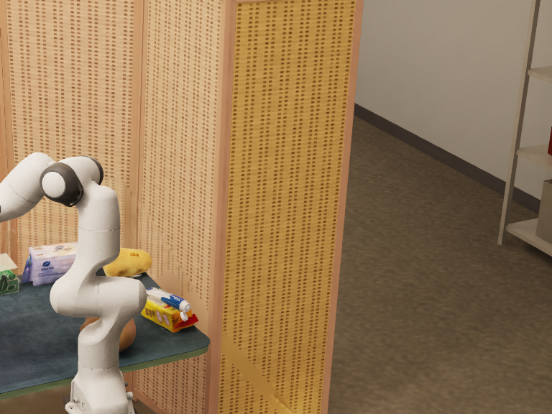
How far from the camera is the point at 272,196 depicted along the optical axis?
4.236 metres

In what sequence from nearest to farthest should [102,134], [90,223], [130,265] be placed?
[90,223] < [130,265] < [102,134]

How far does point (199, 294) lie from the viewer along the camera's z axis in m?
4.354

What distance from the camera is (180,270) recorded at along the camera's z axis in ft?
14.488

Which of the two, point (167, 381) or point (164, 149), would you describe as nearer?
point (164, 149)

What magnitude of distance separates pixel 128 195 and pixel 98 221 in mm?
1320

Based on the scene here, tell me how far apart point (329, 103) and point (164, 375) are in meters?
1.234

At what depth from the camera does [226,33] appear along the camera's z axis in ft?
12.852

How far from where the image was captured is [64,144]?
14.893 feet

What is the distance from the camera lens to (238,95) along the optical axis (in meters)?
4.029

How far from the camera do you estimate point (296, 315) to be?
447.9 cm

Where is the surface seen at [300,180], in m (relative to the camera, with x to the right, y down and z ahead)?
(0.085, -0.090, 4.266)

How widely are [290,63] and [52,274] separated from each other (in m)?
1.057

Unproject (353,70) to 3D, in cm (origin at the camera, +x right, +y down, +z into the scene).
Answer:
(26.4, -46.1, 419.7)

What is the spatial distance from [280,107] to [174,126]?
39.7 cm

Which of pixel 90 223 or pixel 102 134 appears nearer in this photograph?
pixel 90 223

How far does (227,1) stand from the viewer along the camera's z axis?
3876 mm

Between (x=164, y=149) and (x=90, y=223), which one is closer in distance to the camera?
(x=90, y=223)

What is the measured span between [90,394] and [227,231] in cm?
101.4

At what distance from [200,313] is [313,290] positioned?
417 millimetres

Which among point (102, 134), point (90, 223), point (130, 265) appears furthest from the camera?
point (102, 134)

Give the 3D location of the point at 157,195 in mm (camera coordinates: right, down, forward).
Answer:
(-423, -42, 4434)

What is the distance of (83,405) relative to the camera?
3375 millimetres
